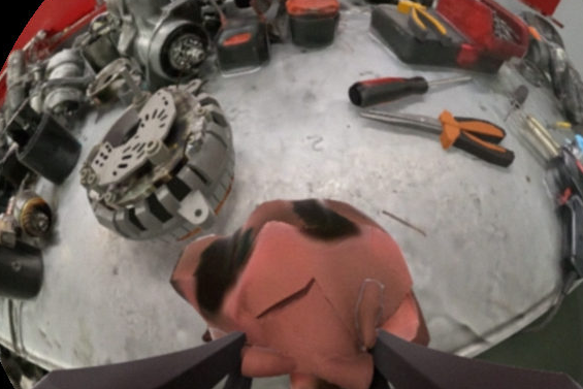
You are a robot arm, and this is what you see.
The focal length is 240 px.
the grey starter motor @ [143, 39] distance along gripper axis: 0.145 metres
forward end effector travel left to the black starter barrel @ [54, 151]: 0.101 metres
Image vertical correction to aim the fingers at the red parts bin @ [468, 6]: Up
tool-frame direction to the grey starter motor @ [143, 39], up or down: Up
